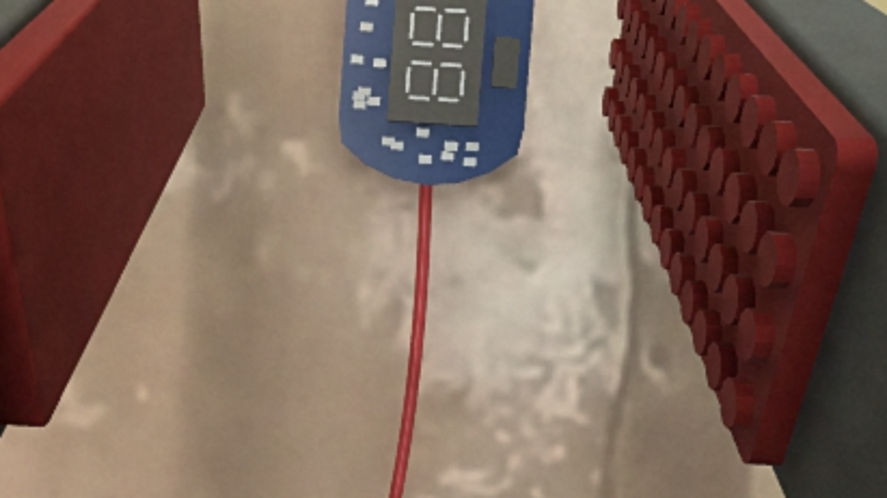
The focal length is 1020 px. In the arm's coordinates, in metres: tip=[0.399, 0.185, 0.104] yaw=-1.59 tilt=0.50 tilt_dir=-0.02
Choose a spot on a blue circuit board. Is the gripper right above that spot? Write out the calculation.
Blue circuit board: pixel (456, 76)
Going straight down, the gripper lands at: (403, 49)
Gap right in the picture ≈ 0.006 m
Gap up in the picture ≈ -0.003 m
Picture right, in the arm's axes = (cos(yaw), sin(yaw)) = (cos(-1.59), sin(-1.59)) = (-0.019, -1.000)
Picture up, in the arm's axes = (-sin(yaw), cos(yaw)) = (1.000, -0.019)
Move = gap right * picture right + gap up * picture up = 0.006 * (-0.019, -1.000) + (-0.003) * (1.000, -0.019) = (-0.003, -0.006) m
Target = tip + move = (0.399, 0.185) + (-0.003, -0.006) = (0.396, 0.179) m
Distance to move = sqrt((-0.003)^2 + (-0.006)^2) = 0.007 m
Lined up (within 0.02 m)? 0.007 < 0.02, so yes
